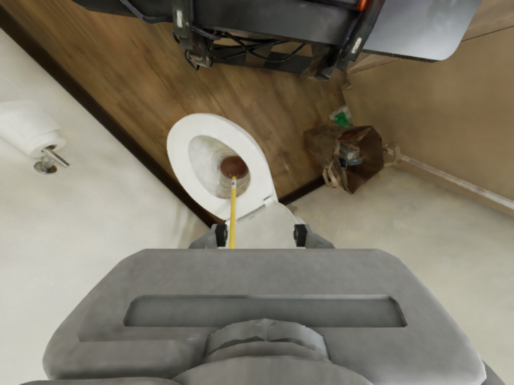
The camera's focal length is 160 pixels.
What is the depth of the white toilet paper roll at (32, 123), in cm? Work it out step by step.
Actual size ≈ 13.4 cm
Endpoints: (13, 145), (43, 111)
Size in the image = √((43 − 13)² + (145 − 111)²) = 45 px
Depth = focal length × actual size / size in the image = 160 × 13.4 / 45 = 47.6 cm
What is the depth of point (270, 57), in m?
0.798
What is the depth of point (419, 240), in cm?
57.7
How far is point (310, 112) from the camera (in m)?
0.990
